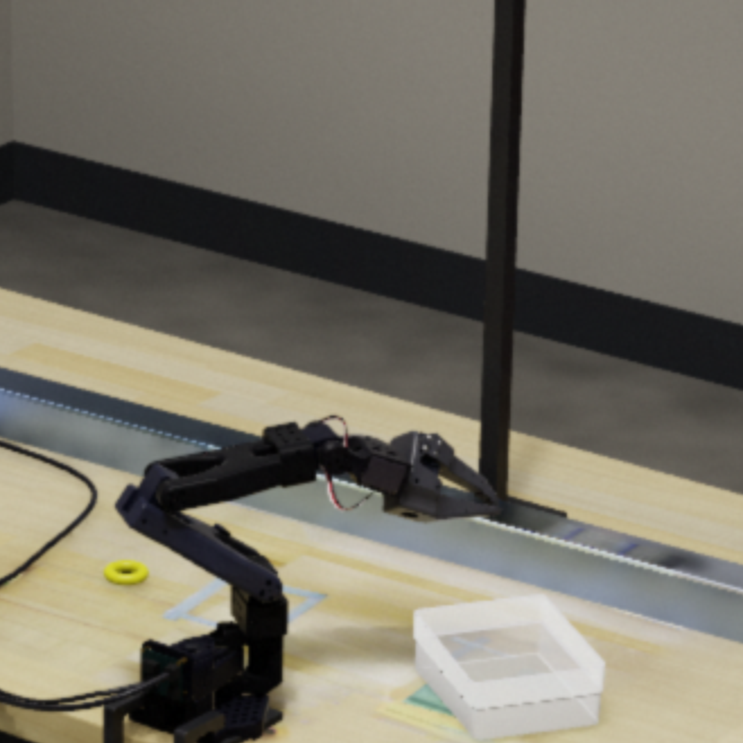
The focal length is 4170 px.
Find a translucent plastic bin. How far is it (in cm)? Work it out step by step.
Pixel: (470, 662)
Edges: (422, 678), (598, 656)
Span in pixels = √((598 − 422)² + (678 − 656)²) = 177 px
True span ≈ 15.2 cm
Distance from the camera = focal length × true span / span in pixels = 4170 × 15.2 / 177 = 358.1 cm
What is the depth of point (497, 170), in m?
3.648
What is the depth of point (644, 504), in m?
3.827
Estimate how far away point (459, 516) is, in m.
3.385
